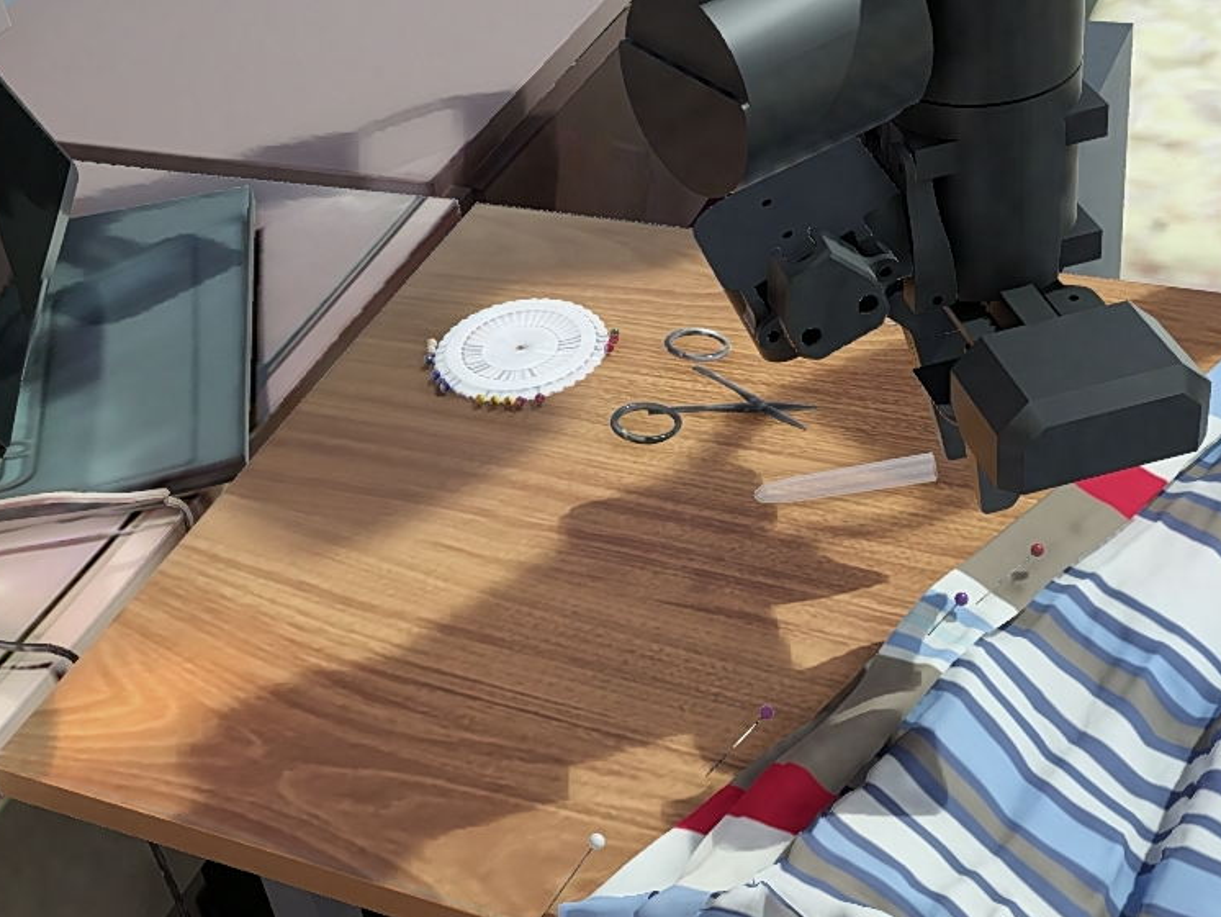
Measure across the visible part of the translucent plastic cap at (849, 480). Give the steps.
True size ~ 6.8 cm
Endpoints: (754, 496), (936, 466)
Apparent size = sqrt((936 - 754)**2 + (496 - 466)**2) = 184 px
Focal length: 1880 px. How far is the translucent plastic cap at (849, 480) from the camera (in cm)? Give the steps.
Depth = focal length * true size / apparent size = 1880 * 6.8 / 184 = 69.5 cm
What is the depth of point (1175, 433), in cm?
51.3
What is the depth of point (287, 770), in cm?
64.6
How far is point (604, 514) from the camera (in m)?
0.73
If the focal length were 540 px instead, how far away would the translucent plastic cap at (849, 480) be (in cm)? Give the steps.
Depth = focal length * true size / apparent size = 540 * 6.8 / 184 = 20.0 cm
